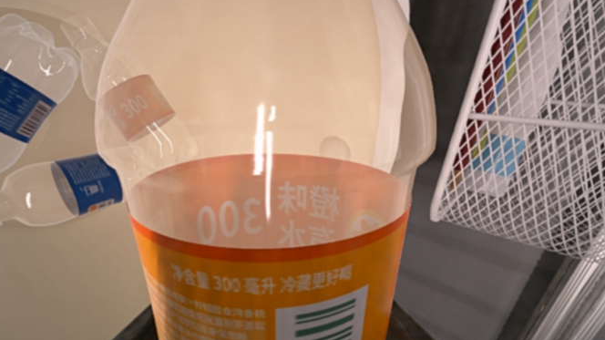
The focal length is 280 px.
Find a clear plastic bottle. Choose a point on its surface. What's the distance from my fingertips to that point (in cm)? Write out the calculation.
Where the fingertips would meet: pixel (272, 305), depth ≈ 9.9 cm
Clear plastic bottle: pixel (224, 67), depth ≈ 3.0 cm
Ahead = object depth - fingertip depth = 3.0 - 9.9 = -6.9 cm
Right of the fingertips ≈ -0.2 cm
Down from the fingertips ≈ -5.0 cm
Distance = √(ahead² + right² + down²) = √((-6.9)² + (-0.2)² + (-5.0)²) = 8.5 cm
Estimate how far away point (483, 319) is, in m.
0.289
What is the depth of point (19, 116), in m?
0.220
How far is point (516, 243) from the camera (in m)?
0.251
